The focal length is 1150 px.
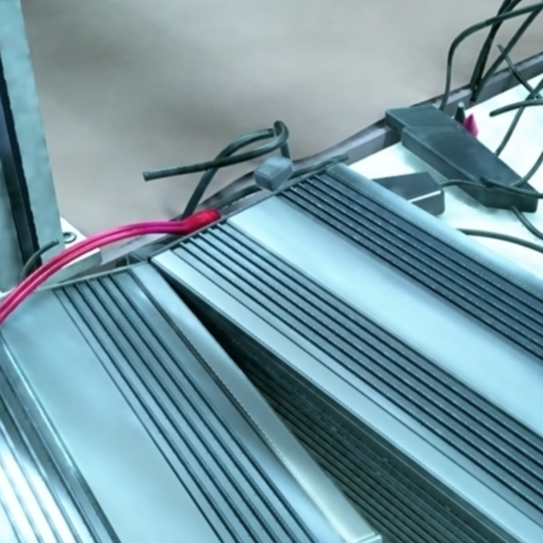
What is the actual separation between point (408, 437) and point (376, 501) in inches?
1.62

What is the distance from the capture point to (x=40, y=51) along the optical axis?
80.7cm

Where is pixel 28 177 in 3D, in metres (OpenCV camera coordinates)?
(-0.117, -0.046, 0.558)

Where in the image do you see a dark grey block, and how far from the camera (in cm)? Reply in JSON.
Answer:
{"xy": [441, 134], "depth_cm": 68.5}

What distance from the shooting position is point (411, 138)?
685 millimetres

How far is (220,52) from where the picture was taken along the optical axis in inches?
31.41

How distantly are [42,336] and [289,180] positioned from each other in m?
0.196

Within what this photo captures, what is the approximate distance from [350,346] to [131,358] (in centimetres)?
9.1

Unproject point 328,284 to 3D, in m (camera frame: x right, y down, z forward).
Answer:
(0.025, 0.006, 0.510)

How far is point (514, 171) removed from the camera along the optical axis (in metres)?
0.655

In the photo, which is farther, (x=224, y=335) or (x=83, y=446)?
(x=224, y=335)

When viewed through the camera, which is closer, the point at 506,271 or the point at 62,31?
the point at 506,271

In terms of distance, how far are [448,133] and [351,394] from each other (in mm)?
275

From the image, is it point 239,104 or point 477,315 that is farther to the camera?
point 239,104

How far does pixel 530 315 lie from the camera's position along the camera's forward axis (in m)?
0.493

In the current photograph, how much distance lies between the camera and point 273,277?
517 millimetres

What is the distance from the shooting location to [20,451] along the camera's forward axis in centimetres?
42.2

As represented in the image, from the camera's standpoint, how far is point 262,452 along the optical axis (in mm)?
422
